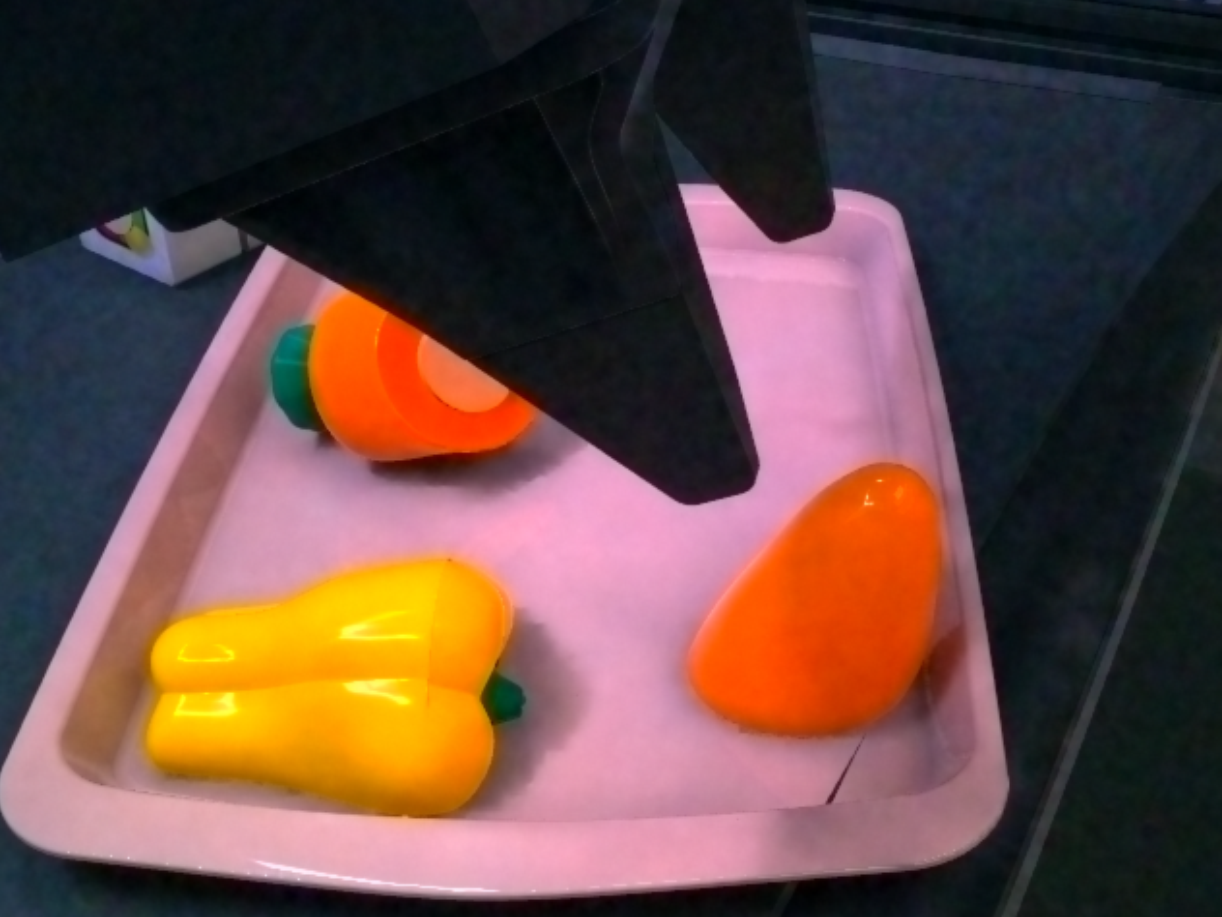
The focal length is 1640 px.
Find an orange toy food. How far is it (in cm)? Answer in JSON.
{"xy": [784, 641], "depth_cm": 25.2}
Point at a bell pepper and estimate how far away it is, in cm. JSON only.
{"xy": [261, 681], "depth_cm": 25.1}
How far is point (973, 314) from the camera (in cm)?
37.2
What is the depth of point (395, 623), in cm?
24.6
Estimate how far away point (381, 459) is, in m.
0.317
